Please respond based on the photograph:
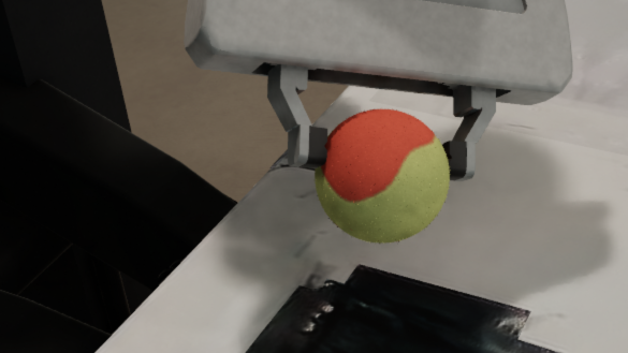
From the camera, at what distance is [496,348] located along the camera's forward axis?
23.46 inches

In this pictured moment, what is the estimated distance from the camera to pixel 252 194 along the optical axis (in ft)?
2.37

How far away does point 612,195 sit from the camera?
2.253 ft

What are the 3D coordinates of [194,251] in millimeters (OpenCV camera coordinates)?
(-69, 44, 683)

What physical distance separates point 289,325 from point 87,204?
56.4 centimetres

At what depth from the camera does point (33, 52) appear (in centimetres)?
123.2

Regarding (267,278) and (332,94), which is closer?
(267,278)

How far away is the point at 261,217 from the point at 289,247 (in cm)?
3.5

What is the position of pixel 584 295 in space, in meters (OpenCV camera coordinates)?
(0.142, 0.062, 0.621)

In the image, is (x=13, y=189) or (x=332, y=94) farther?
(x=332, y=94)

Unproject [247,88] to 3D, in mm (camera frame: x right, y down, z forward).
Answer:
(-130, -172, 2293)

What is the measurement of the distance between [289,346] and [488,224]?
144 mm

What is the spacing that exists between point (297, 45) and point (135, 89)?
181.0 centimetres

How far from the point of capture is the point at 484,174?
71.6 cm

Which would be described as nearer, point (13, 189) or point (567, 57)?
point (567, 57)

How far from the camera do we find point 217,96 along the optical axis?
2282 mm

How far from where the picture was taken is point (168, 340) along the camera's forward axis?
624mm

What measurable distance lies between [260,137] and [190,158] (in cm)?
13.4

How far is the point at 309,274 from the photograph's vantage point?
0.66 m

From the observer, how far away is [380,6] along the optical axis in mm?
580

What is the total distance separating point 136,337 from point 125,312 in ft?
2.69

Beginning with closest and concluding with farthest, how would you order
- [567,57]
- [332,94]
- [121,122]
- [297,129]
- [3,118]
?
[297,129] < [567,57] < [3,118] < [121,122] < [332,94]

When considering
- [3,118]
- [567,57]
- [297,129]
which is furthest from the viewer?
[3,118]
